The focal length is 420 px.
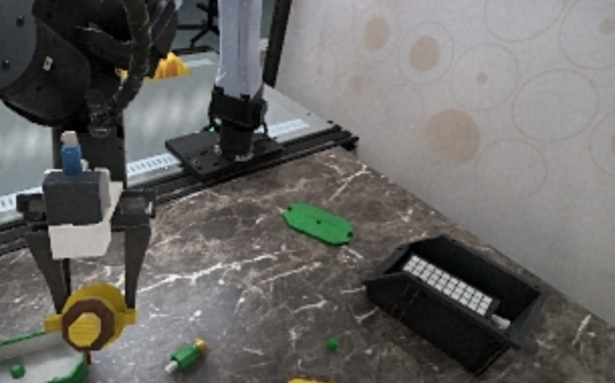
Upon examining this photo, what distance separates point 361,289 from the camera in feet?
2.007

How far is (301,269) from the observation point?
612 millimetres

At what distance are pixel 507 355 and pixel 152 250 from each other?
48.9 cm

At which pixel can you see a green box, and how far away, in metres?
[25,349], 0.376 metres

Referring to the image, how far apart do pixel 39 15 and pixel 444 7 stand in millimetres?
708

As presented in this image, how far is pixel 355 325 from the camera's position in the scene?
554 millimetres

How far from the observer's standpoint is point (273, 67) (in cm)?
109.4

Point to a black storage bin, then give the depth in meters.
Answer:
(521,309), 0.602 meters

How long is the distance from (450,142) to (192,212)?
49.1cm

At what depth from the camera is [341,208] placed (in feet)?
2.495

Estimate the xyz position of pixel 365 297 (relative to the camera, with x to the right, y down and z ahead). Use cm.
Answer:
(6.5, 15.4, 60.1)

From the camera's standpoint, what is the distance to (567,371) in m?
0.591

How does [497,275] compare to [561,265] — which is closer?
[497,275]

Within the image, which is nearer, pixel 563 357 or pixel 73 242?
pixel 73 242

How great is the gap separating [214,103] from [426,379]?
19.56 inches

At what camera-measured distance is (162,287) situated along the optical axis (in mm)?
513

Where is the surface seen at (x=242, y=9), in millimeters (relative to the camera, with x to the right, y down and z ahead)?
(-98, -227, 554)

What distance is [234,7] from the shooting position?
55.2 cm
